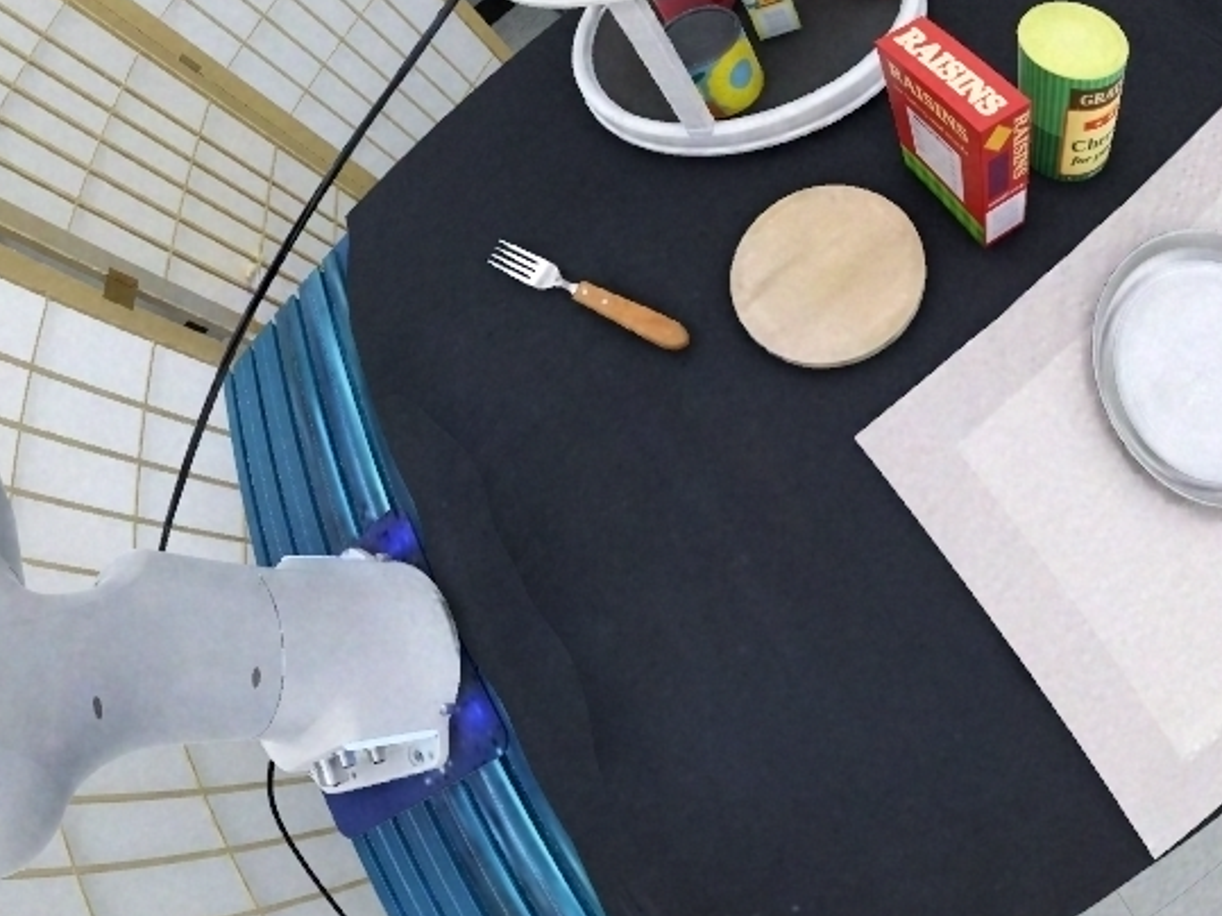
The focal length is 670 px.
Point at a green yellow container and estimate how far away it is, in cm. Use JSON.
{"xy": [1059, 80], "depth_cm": 28.7}
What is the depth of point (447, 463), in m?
0.488
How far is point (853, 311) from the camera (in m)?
0.390
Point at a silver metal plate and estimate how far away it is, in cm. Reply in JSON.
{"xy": [1220, 388], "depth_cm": 29.7}
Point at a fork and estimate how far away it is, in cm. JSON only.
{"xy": [635, 316], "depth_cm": 44.6}
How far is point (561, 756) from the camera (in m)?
0.391
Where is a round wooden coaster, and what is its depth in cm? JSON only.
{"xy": [858, 273], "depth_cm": 39.5}
